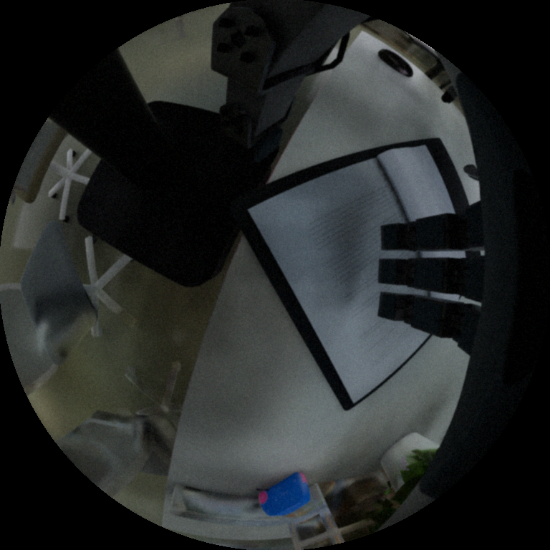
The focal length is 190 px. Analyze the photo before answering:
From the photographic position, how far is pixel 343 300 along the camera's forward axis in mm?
204

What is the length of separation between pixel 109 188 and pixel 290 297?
699 mm

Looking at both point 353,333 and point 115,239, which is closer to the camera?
point 353,333

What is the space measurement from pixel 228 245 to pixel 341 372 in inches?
22.98

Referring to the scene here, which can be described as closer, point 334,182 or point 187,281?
point 334,182

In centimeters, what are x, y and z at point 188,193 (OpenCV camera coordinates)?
(-25.3, -24.0, 48.3)

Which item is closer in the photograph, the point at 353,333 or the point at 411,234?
the point at 411,234

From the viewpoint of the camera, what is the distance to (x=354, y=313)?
0.208 metres

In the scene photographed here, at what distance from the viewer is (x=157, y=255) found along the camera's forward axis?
1.575 feet

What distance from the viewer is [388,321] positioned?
0.719ft

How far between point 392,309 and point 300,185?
155mm

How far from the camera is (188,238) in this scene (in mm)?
494

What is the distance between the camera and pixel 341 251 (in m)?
0.200

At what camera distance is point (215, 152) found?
48.6 centimetres

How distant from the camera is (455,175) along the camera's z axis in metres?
0.246

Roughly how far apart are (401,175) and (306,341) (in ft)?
0.799

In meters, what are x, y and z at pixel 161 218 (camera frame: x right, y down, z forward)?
(-0.334, -0.165, 0.475)
